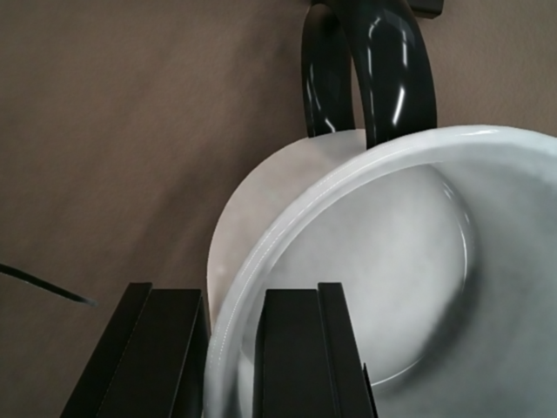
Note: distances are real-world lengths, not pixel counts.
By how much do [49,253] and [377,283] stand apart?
0.338 feet

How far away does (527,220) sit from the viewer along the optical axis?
143mm

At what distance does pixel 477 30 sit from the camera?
0.20 metres

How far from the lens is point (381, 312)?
18.3cm

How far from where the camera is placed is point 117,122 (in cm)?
18.7

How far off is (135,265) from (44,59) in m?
0.07

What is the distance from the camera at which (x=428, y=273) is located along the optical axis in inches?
7.21

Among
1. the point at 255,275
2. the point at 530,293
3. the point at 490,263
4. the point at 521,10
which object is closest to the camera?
the point at 255,275

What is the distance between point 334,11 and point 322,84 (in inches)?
1.76

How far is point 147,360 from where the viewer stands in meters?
0.10

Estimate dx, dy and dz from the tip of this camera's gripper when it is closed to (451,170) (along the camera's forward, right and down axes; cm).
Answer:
(3.9, 5.5, -3.5)

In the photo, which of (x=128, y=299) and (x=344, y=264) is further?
(x=344, y=264)

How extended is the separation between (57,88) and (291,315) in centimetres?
11.7

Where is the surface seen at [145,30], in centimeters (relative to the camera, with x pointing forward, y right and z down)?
(18.5, -4.1, -5.5)

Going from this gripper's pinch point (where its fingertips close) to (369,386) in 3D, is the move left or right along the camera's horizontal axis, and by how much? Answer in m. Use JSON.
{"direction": "right", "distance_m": 0.024}

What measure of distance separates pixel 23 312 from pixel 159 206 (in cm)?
5.4

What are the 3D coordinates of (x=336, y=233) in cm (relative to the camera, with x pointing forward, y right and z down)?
(17.7, 1.7, 0.7)

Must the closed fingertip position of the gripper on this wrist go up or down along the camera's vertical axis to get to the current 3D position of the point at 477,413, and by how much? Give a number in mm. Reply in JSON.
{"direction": "down", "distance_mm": 29}

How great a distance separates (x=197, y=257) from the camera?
0.19m

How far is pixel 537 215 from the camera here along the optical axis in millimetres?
136

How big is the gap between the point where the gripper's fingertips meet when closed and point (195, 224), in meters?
0.08

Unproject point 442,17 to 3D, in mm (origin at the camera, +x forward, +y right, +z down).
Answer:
(196, 54, -63)

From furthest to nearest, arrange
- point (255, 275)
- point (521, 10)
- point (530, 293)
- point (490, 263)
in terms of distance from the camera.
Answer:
point (521, 10) → point (490, 263) → point (530, 293) → point (255, 275)

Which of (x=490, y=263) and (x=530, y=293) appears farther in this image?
(x=490, y=263)

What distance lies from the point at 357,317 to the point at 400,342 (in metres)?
0.02

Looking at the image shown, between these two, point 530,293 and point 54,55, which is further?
point 54,55

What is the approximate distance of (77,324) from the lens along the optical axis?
19.2 cm
